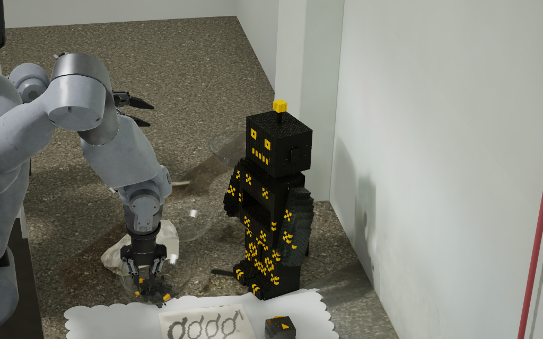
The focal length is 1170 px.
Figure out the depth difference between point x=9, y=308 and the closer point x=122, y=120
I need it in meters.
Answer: By about 0.43 metres.
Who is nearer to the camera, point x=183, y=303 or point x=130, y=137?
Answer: Going with point x=130, y=137.
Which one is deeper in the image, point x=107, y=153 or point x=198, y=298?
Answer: The more distant is point x=198, y=298.
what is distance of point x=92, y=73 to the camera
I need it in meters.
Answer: It's 1.89 metres away.
